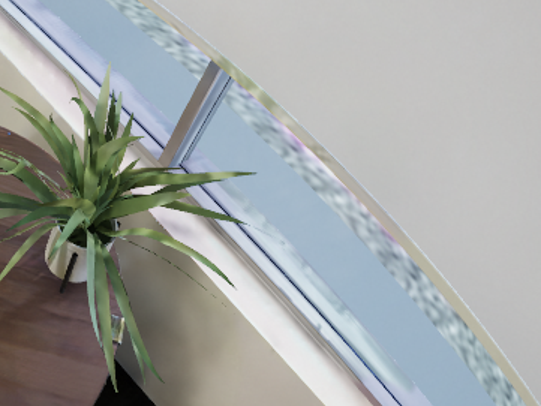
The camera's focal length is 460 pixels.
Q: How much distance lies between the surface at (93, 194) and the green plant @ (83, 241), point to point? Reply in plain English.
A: ~86 millimeters
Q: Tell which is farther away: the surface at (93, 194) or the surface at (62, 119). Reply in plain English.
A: The surface at (62, 119) is deeper.
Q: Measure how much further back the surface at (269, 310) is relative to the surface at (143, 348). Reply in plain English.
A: Estimated 590 millimeters.
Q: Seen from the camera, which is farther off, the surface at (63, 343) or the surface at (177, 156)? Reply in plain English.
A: Probably the surface at (177, 156).
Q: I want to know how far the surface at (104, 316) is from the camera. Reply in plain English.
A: Somewhere near 563 millimeters.
